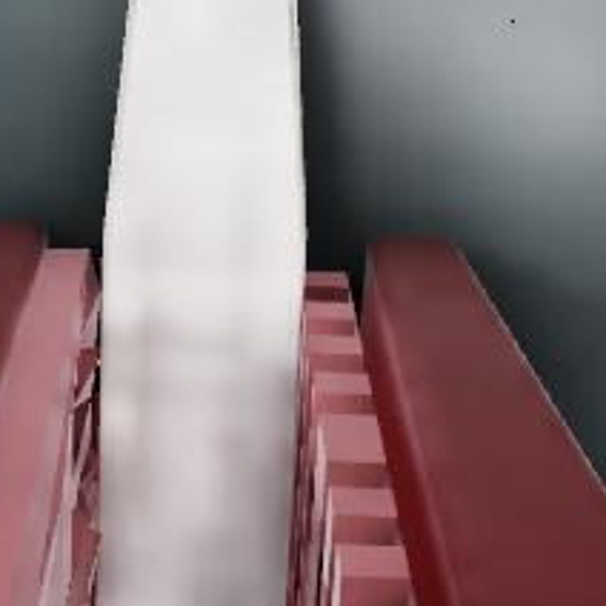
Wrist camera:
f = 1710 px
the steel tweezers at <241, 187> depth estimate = 2.7 in.
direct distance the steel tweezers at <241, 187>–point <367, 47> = 0.4 in.
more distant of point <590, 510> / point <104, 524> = Point <104, 524>.
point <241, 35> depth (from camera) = 2.7 in.
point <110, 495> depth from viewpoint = 2.9 in.
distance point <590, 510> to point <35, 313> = 1.0 in.
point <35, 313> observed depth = 2.6 in.
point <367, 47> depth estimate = 2.9 in.
